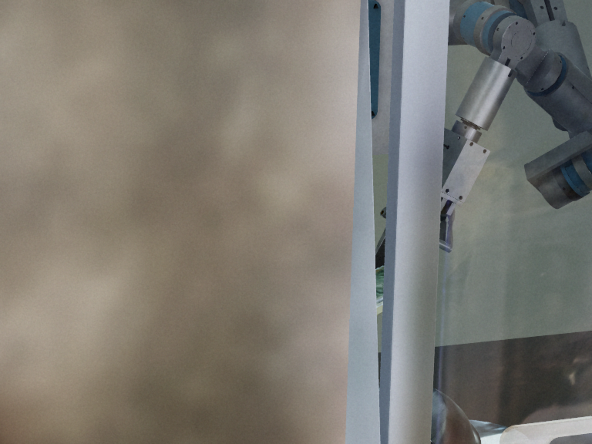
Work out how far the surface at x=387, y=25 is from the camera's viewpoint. Maybe 337 cm.
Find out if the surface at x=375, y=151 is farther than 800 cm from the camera no
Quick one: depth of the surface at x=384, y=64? Roughly 338 cm.
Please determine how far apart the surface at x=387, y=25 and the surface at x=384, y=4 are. About 3 cm, straight-line.
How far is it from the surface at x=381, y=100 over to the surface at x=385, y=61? Straight line: 6 cm.
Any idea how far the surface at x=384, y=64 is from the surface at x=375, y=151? The distance is about 13 cm.
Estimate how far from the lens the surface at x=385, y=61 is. About 338 cm.
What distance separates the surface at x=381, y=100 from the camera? It's about 340 cm away.
